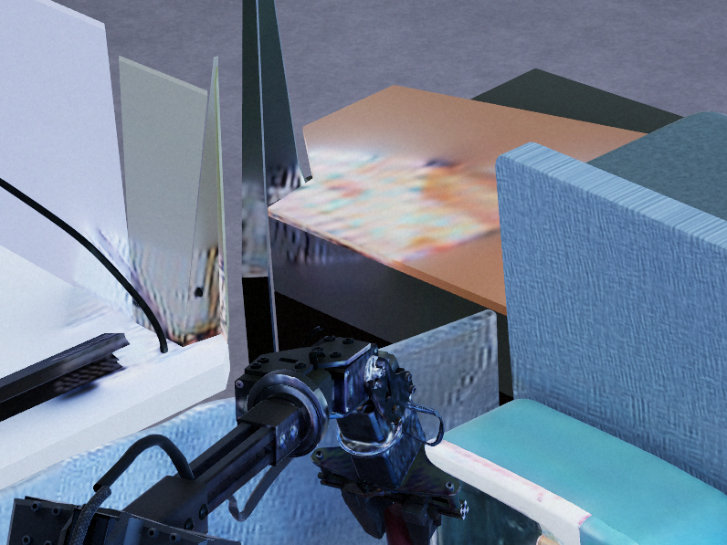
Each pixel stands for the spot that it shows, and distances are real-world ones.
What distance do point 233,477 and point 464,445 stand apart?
1.051ft

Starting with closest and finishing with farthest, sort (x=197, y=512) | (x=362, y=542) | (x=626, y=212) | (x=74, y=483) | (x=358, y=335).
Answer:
(x=197, y=512)
(x=626, y=212)
(x=74, y=483)
(x=362, y=542)
(x=358, y=335)

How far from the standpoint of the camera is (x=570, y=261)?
5.204 ft

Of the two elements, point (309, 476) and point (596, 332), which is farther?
point (309, 476)

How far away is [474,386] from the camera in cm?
184.1

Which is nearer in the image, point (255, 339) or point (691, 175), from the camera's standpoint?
point (691, 175)

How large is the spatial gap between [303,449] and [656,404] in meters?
0.30

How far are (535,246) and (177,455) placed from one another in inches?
17.17

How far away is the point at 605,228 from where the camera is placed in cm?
154.7

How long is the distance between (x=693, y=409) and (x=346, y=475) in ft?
0.74

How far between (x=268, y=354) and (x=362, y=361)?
0.178 feet

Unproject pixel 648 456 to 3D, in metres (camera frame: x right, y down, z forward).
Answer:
(0.184, 0.119, 1.565)

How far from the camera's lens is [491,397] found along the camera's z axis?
1.85 meters

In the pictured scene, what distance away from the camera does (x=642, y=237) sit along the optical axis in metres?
1.52

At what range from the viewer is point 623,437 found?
5.278 feet

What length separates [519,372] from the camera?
167.0 centimetres

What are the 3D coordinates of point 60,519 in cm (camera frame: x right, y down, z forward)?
(-14.8, 12.1, 119.1)

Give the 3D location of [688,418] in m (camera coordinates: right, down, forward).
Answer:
(0.207, 0.093, 1.552)

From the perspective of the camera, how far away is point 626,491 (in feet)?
5.02

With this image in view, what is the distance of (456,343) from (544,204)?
0.26 m

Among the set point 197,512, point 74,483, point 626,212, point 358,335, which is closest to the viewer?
point 197,512

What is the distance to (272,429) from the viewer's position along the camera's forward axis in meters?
1.33

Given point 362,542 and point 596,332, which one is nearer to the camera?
point 596,332
